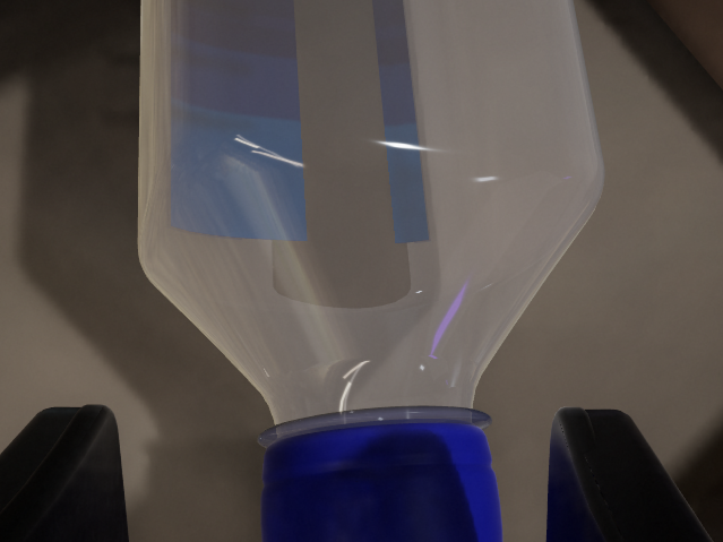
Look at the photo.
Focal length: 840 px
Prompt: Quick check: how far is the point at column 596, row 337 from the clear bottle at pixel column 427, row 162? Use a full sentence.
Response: The clear bottle at pixel column 427, row 162 lies at a distance from the point at column 596, row 337 of about 8.1 centimetres.

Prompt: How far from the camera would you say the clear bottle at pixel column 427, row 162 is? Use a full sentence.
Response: The clear bottle at pixel column 427, row 162 lies at roughly 9.5 centimetres from the camera.

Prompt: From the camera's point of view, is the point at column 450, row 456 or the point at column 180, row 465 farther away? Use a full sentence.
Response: Comparing the point at column 180, row 465 with the point at column 450, row 456, the object at greater depth is the point at column 180, row 465.

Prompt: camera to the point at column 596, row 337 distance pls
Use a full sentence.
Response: Relative to the camera, the point at column 596, row 337 sits at a depth of 16.2 centimetres.

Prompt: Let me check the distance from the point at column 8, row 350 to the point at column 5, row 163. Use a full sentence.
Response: The actual distance between the point at column 8, row 350 and the point at column 5, row 163 is close to 3.3 centimetres.

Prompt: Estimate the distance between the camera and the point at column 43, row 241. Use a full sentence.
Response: Looking through the camera, the point at column 43, row 241 is about 14.1 centimetres away.

